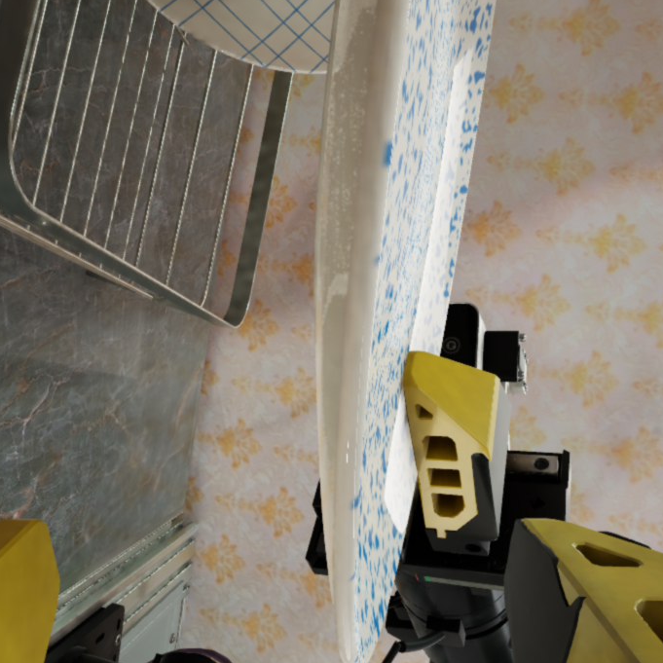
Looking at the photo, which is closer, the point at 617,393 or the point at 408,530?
the point at 408,530

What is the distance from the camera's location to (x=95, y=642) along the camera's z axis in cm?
62.3

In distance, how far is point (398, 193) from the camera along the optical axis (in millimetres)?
161

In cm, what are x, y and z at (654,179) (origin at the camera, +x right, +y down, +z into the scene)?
(32.6, -15.3, 79.0)

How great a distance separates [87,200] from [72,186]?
22 mm

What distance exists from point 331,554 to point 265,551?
2.683 ft

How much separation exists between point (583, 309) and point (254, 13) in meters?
0.507

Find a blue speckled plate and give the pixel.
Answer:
[433,74]

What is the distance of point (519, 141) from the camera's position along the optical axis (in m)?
0.813

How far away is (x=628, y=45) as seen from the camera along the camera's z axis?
791 mm

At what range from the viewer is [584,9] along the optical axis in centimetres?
79.7

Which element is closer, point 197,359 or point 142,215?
point 142,215

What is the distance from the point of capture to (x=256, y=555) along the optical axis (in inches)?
34.57

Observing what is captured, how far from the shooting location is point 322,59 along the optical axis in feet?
1.444

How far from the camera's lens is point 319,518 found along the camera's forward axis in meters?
0.324

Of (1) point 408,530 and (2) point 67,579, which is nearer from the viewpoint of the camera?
(1) point 408,530

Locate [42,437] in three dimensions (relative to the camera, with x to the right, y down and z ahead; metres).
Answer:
(-0.202, 0.074, 0.508)

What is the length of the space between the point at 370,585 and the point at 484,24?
0.680 feet
